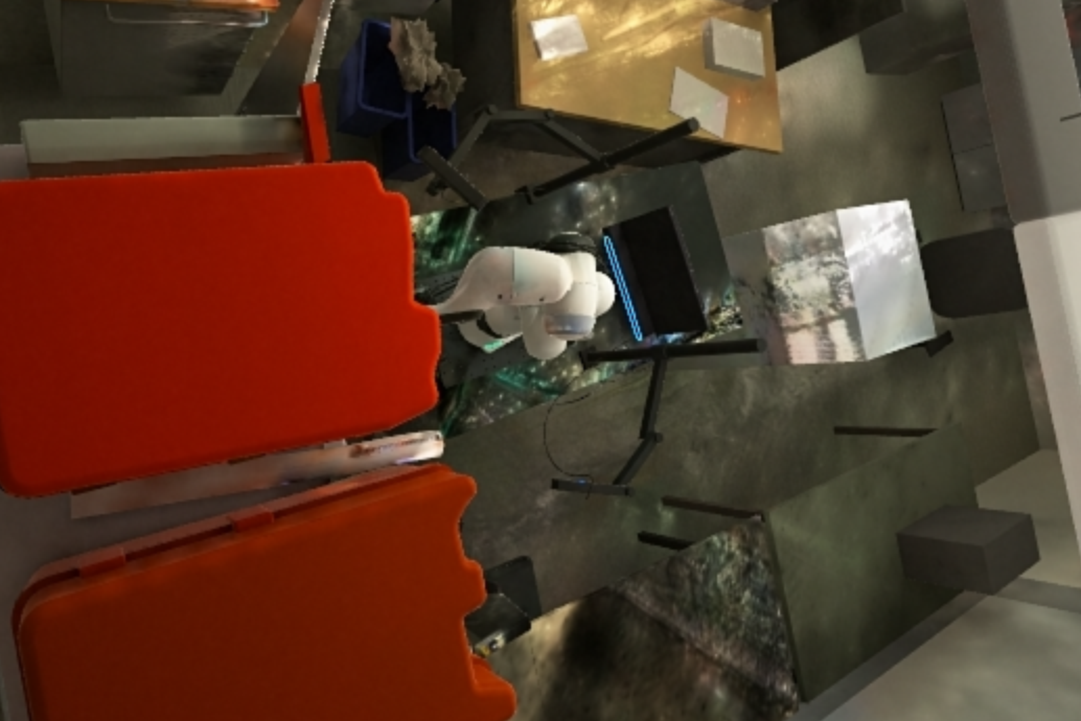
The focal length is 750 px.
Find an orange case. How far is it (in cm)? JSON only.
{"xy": [162, 310], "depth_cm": 82.4}
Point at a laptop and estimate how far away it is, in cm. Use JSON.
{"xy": [653, 289], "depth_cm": 233.2}
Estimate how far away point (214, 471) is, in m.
1.02
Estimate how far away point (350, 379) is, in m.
0.93
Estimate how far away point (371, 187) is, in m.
0.97
